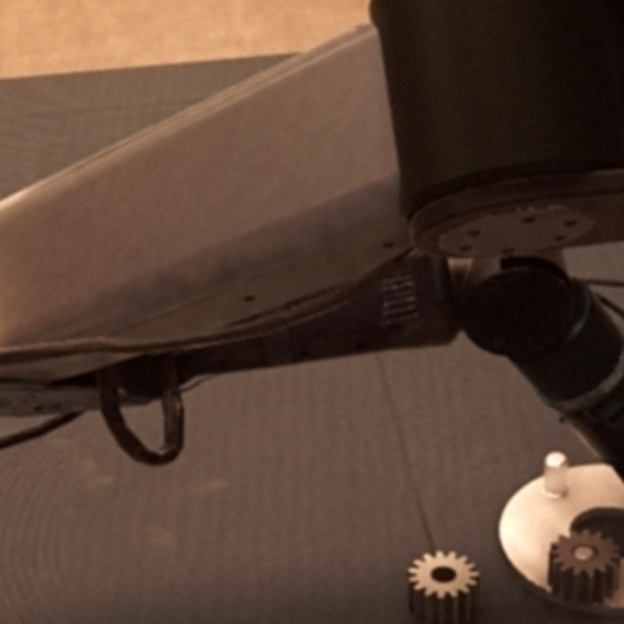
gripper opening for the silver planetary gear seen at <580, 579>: 4.2 cm.
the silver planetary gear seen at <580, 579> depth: 108.8 cm.
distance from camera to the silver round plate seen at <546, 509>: 117.3 cm.
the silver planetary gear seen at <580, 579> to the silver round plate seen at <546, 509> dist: 9.3 cm.
